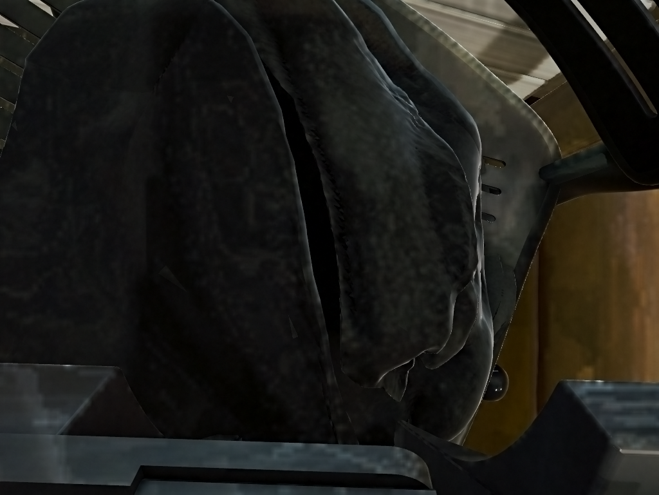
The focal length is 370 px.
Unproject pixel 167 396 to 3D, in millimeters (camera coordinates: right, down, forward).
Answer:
(-51, 47, 117)

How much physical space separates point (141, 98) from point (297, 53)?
0.215 ft

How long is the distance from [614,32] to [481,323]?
0.176 metres

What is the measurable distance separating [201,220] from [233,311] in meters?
0.032

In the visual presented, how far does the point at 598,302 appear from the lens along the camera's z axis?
1.371 feet

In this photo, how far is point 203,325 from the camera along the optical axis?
4.47 inches

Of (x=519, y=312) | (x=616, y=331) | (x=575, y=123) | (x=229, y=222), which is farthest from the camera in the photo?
(x=519, y=312)

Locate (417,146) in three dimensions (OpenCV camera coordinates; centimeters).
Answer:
(3.9, -4.5, 16.5)

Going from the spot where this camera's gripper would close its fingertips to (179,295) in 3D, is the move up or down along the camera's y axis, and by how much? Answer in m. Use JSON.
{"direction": "up", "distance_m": 0.058}

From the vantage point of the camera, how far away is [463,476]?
0.079 meters

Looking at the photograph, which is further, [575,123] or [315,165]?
[575,123]

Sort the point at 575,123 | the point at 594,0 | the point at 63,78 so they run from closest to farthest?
1. the point at 63,78
2. the point at 594,0
3. the point at 575,123

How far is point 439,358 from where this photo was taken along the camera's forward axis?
0.162 m

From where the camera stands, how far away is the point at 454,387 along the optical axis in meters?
0.195

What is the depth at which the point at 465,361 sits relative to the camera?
0.690 feet

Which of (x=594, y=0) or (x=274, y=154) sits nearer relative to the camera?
(x=274, y=154)

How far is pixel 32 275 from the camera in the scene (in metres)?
0.134

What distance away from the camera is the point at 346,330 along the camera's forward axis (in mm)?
118

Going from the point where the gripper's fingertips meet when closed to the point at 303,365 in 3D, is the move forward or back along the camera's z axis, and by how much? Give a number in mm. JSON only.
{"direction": "back", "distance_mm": 42}

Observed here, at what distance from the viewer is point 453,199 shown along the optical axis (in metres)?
0.149

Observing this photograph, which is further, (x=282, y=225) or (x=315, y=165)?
(x=315, y=165)

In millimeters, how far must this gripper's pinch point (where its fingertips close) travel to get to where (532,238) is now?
236

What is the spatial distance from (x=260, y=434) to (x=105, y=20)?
0.621ft

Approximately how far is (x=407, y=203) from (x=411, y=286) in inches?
1.29

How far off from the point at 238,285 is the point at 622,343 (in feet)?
1.473

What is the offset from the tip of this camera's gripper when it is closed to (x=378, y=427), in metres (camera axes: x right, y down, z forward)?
(0.025, 0.019, 0.039)

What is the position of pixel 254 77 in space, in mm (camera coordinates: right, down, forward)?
(-28, -64, 139)
